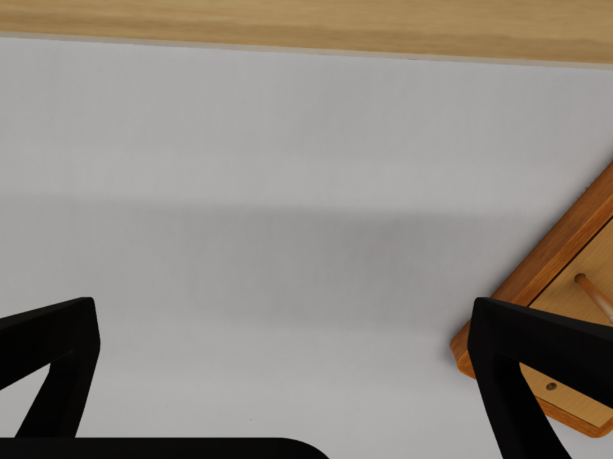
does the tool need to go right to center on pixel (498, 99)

yes

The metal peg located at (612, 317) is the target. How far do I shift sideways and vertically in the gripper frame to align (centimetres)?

Shift 16.2 cm to the right and 6.9 cm down.

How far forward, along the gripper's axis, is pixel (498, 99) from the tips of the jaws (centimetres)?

That'd be 17.3 cm.

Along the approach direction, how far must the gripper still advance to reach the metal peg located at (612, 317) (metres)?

Estimated 0.116 m.

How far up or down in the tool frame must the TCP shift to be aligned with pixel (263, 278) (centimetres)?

The TCP, moving up or down in the gripper's own frame to center on pixel (263, 278), needs to go 8.3 cm down.

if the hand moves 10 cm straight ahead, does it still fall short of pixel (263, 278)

yes

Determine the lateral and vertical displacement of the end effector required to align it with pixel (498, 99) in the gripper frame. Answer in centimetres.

The sideways and vertical offset from the gripper's axis to pixel (498, 99) is 11.2 cm to the right and 2.6 cm up.

